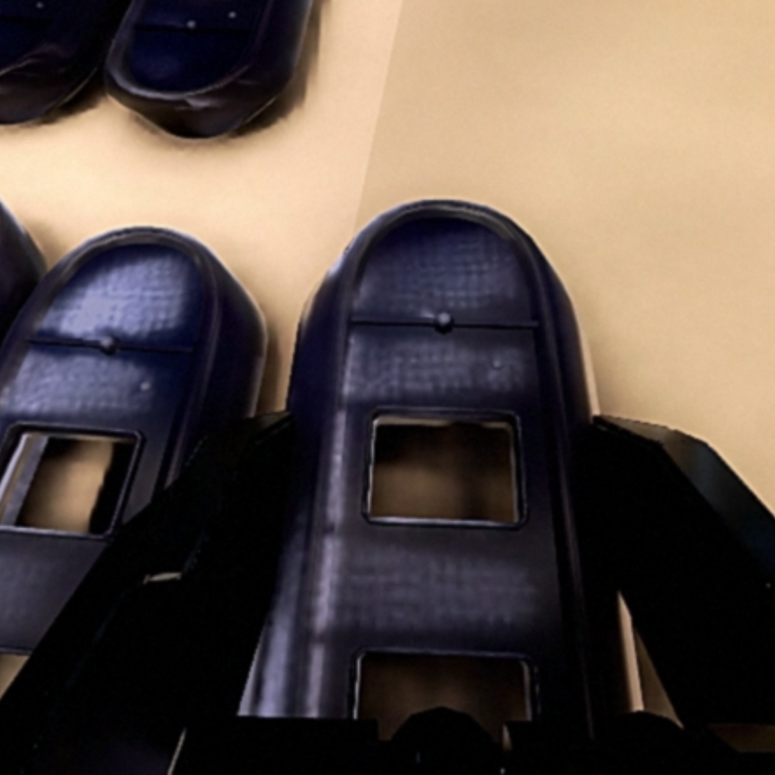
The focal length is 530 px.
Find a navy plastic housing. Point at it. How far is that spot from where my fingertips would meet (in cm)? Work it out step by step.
Where the fingertips would meet: pixel (439, 421), depth ~ 10.7 cm
Navy plastic housing: pixel (177, 58), depth ~ 15.5 cm
Forward = object depth - fingertip depth = 15.5 - 10.7 = 4.8 cm
Right of the fingertips ~ -7.2 cm
Down from the fingertips ~ -10.0 cm
Total distance = sqrt(forward**2 + right**2 + down**2) = sqrt(4.8**2 + (-7.2)**2 + (-10.0)**2) = 13.2 cm
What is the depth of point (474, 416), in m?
0.095
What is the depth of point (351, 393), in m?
0.097
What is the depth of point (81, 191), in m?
0.155
